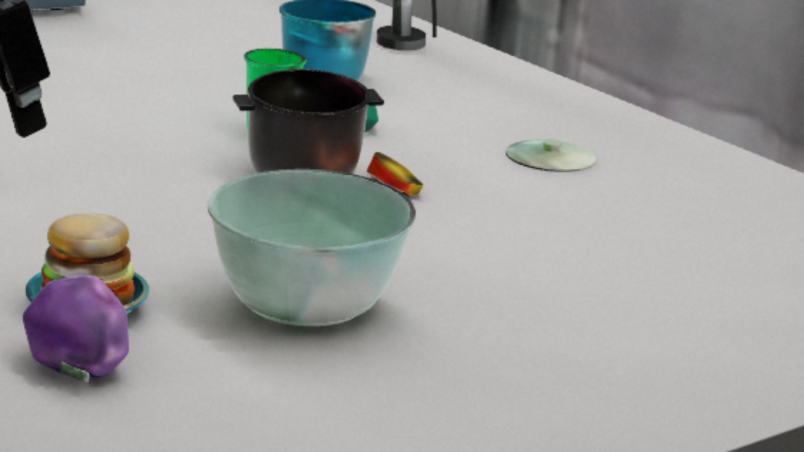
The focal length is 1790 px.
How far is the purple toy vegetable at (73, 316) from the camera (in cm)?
131.3
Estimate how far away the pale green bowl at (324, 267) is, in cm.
136.7
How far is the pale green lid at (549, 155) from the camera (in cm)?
183.0
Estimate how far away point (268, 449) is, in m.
1.20
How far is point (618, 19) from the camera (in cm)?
216.0
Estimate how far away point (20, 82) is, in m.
1.21
